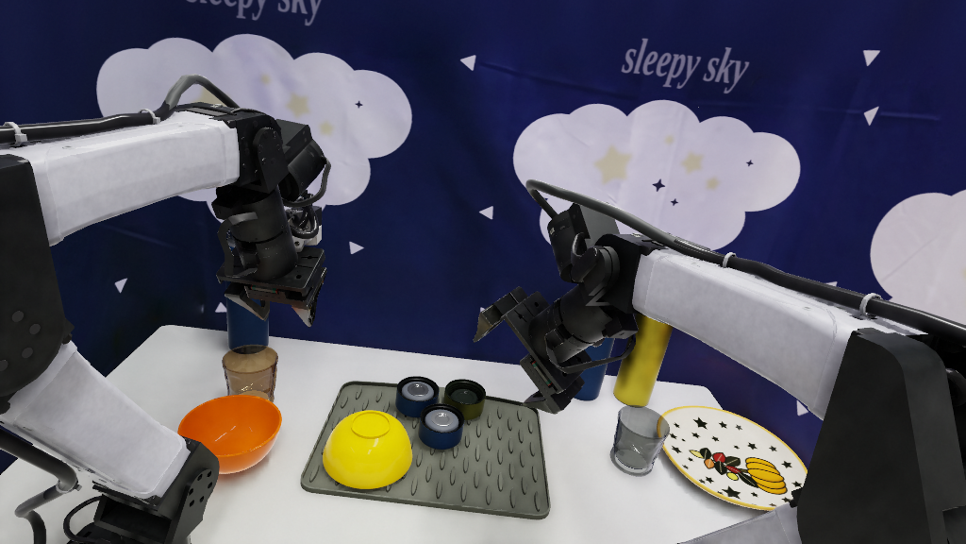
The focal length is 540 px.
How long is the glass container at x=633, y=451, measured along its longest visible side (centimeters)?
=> around 10.0 cm
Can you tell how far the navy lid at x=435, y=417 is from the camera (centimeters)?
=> around 77.2 cm
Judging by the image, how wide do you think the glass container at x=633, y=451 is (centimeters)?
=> around 6.8 cm
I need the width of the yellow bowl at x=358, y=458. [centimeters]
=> around 11.2 cm
